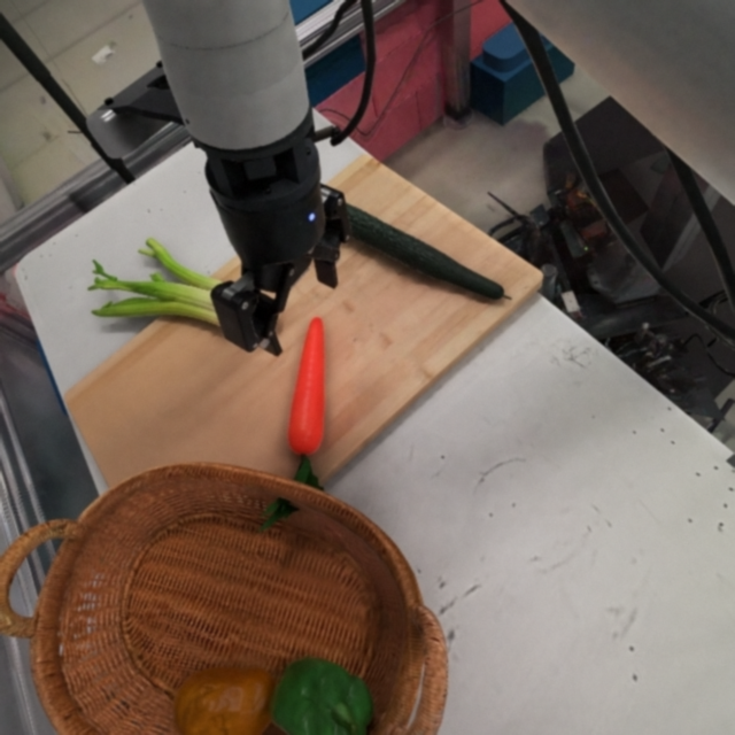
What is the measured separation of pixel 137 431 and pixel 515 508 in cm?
47.2

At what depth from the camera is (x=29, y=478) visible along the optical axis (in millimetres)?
761

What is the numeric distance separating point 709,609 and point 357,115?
1.655ft

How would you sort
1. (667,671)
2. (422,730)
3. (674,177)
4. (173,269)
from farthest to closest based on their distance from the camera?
(674,177)
(173,269)
(667,671)
(422,730)

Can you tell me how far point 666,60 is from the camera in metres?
0.036

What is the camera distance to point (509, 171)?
1.398 meters

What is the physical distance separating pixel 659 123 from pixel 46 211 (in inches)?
49.25

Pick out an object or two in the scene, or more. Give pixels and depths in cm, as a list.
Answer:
- green bell pepper (340, 699): 38.9 cm
- dark green cucumber (418, 260): 58.6 cm
- green celery (201, 289): 65.0 cm

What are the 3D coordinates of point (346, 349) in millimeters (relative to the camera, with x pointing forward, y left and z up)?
(592, 27, 22)

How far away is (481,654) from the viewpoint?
444 mm

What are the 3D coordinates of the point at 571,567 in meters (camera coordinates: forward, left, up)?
(0.457, -0.198, -0.194)

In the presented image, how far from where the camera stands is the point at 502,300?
57.3cm

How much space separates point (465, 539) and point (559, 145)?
91.0cm

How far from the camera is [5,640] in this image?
1.959 feet

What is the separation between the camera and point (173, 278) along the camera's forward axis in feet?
2.421

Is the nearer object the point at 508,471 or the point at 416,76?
the point at 508,471

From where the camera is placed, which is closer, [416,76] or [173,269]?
[173,269]

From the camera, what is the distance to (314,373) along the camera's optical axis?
0.555m
